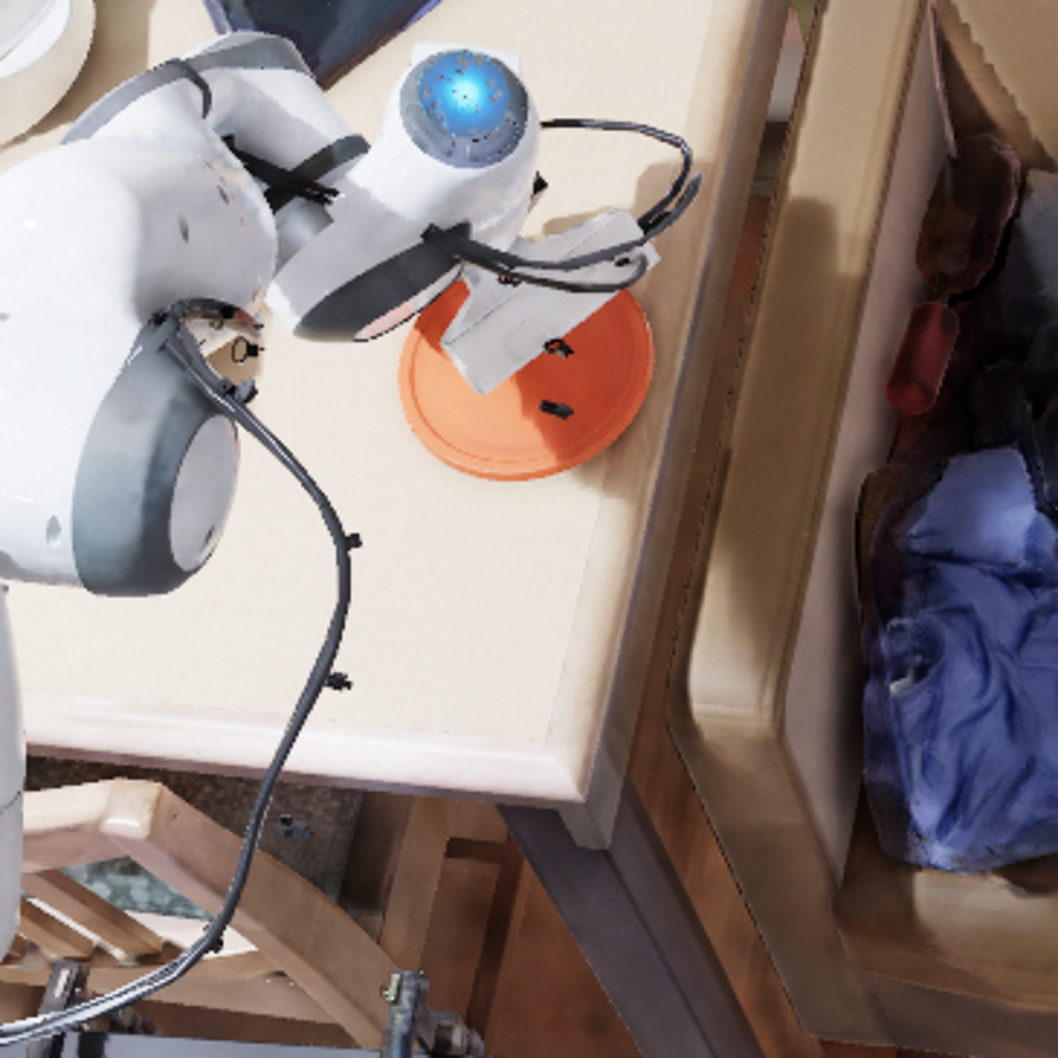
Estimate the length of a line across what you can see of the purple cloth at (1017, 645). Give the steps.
True size ≈ 24.9 cm
Endpoints: (985, 449), (1047, 823)
Apparent size = √((1047 - 985)² + (823 - 449)²) = 379 px
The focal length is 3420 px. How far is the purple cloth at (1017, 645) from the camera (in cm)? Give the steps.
Distance from the camera = focal length × true size / apparent size = 3420 × 24.9 / 379 = 224.7 cm
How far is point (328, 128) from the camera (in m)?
1.826
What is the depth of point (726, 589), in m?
2.092
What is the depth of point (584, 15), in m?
2.234
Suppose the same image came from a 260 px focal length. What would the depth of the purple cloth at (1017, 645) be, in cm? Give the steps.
Distance from the camera = focal length × true size / apparent size = 260 × 24.9 / 379 = 17.1 cm
